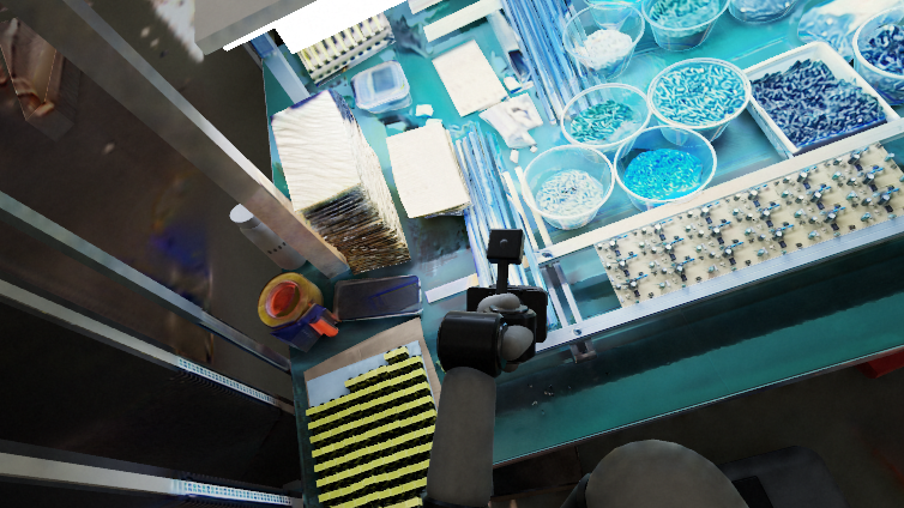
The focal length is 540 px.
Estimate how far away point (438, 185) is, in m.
0.979
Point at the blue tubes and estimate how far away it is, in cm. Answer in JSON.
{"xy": [553, 5], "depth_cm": 110.6}
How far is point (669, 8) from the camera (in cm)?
102.9
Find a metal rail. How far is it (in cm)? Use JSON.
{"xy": [736, 280], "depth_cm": 76.4}
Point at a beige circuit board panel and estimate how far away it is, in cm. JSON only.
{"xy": [845, 182], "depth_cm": 76.0}
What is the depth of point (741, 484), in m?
1.110
